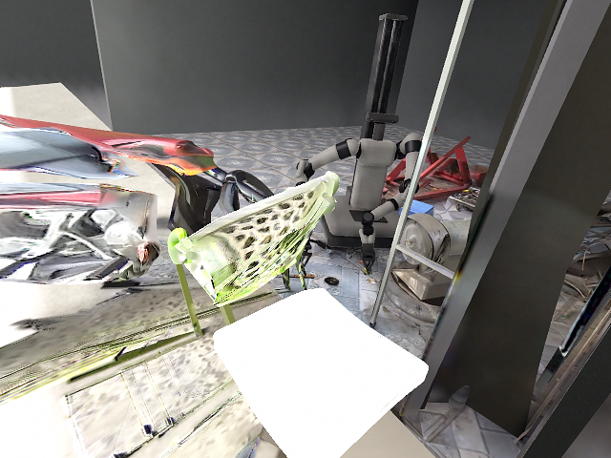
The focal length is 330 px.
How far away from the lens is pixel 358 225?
187.6cm

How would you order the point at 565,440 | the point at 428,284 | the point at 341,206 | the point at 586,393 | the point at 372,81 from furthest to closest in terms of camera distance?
1. the point at 341,206
2. the point at 372,81
3. the point at 428,284
4. the point at 565,440
5. the point at 586,393

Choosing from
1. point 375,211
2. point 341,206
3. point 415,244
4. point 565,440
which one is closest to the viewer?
point 565,440

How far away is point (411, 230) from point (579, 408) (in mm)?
793

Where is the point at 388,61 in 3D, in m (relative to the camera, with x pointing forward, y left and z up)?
(1.748, -0.433, 0.878)

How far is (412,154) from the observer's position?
175.3cm

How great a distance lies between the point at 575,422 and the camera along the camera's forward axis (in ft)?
2.185

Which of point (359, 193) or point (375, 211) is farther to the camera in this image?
point (359, 193)

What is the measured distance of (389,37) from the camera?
5.614ft

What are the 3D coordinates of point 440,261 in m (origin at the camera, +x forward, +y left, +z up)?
(1.283, -0.520, -0.127)

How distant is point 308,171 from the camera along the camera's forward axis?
175.6 centimetres

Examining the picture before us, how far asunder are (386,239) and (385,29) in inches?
43.48

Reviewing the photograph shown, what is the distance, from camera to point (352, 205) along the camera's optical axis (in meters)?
2.001

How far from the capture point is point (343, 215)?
195.5cm

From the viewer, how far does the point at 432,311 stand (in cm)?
142.5

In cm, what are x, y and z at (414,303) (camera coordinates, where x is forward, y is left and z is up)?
(145.6, -47.7, -32.7)

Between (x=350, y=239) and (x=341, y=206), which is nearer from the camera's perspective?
(x=350, y=239)

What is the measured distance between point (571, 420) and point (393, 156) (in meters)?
1.413

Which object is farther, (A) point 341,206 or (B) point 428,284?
(A) point 341,206

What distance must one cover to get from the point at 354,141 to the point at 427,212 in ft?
2.904

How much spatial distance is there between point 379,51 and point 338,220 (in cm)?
91.5

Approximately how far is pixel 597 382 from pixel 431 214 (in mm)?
1857

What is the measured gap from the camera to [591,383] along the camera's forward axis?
630 millimetres
